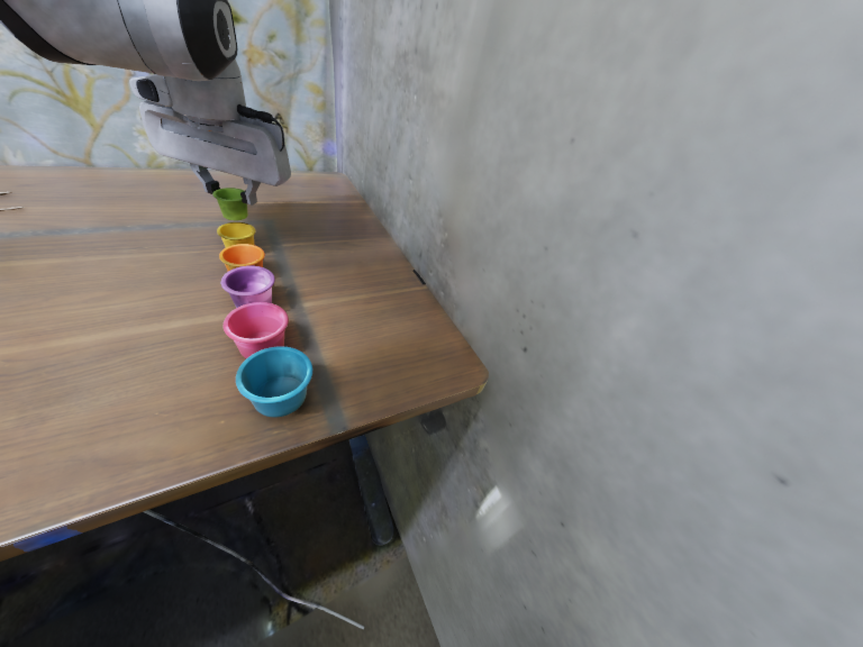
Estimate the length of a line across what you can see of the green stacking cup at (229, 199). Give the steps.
Real span ≈ 5.6 cm
Edge pixels: (226, 187), (234, 220)
Span in pixels = sqrt((234 - 226)^2 + (220 - 187)^2) = 34 px
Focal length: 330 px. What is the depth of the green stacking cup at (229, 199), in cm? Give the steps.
Distance = focal length * real span / span in pixels = 330 * 5.6 / 34 = 54.4 cm
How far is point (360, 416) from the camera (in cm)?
38.2
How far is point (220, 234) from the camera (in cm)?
52.1
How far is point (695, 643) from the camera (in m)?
0.279
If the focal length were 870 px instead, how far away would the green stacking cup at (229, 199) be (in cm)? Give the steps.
Distance = focal length * real span / span in pixels = 870 * 5.6 / 34 = 143.3 cm
